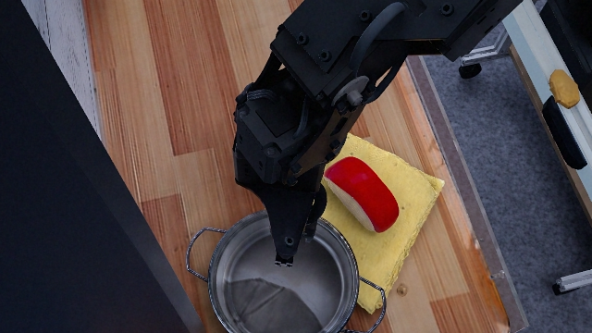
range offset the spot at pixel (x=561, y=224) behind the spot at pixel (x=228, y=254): 67 centimetres.
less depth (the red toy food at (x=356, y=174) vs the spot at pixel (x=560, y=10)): The red toy food at (x=356, y=174).
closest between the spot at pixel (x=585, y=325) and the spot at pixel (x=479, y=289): The spot at pixel (x=479, y=289).
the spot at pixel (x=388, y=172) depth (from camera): 46 centimetres.
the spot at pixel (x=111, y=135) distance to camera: 48 centimetres.
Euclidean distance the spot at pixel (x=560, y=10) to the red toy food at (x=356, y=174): 25 centimetres.
